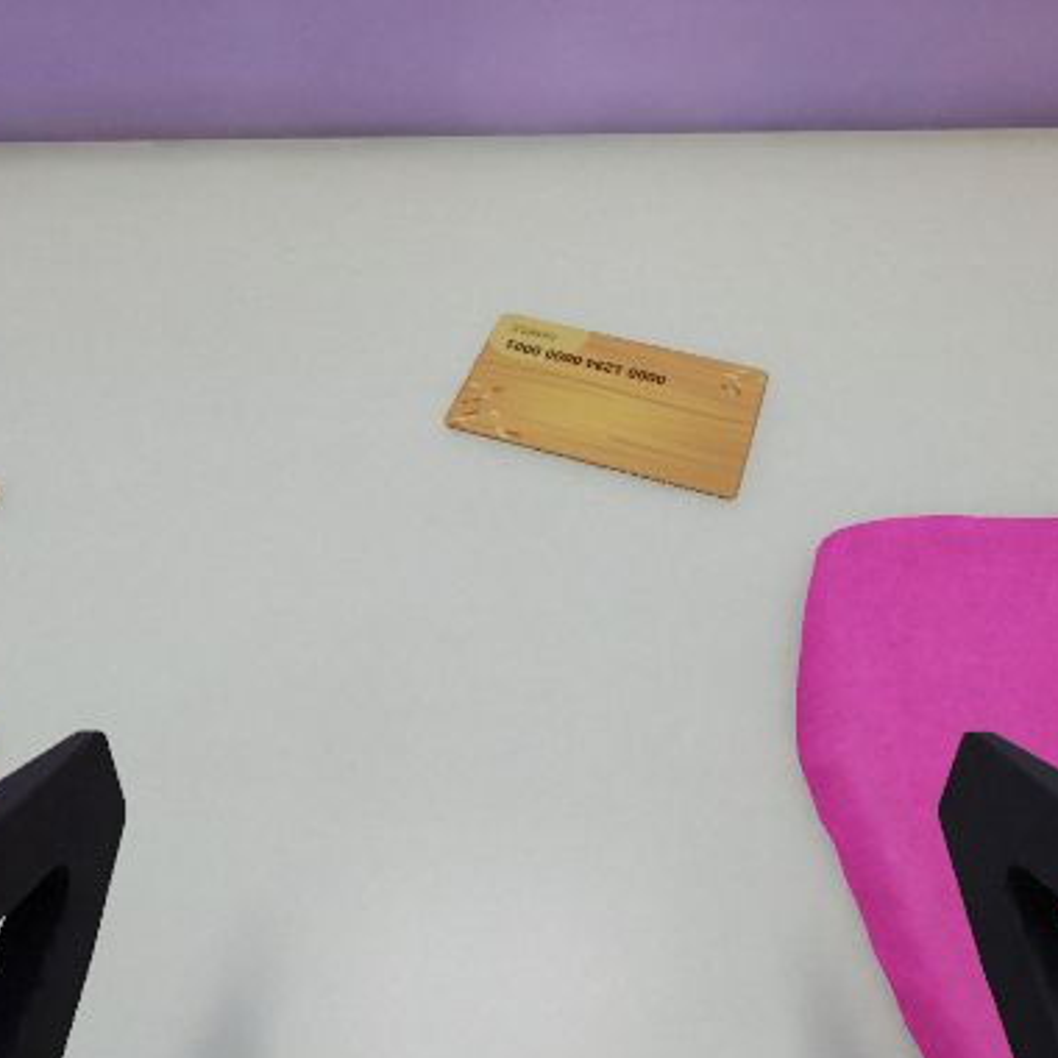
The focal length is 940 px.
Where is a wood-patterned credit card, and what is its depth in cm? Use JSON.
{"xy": [611, 416], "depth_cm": 27.6}
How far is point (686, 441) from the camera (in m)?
0.269
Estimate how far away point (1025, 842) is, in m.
0.095
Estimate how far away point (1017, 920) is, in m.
0.098
